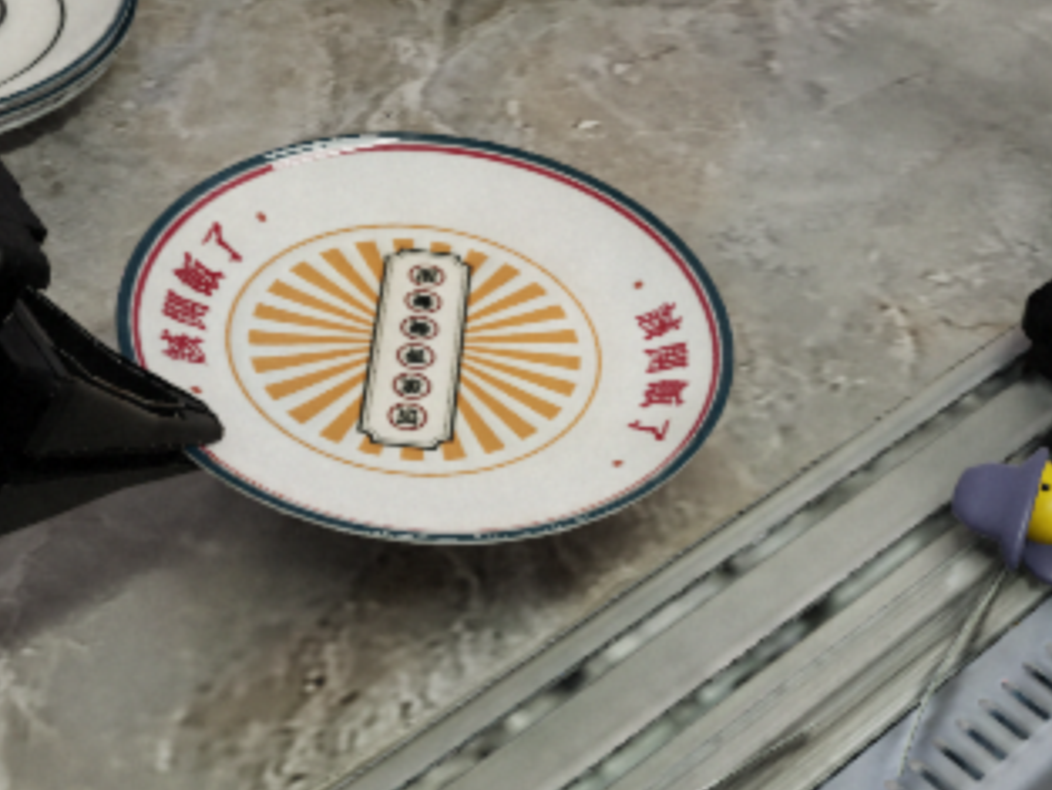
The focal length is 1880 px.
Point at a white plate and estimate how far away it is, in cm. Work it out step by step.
Pixel: (452, 324)
Opposite edges: (117, 337), (732, 337)
Span in pixels = 732 - 117 = 615 px
Real span ~ 17.8 cm
Depth = focal length * real span / span in pixels = 1880 * 17.8 / 615 = 54.4 cm
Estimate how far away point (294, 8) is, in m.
0.767
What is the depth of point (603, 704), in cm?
54.9
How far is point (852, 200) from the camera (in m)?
0.731
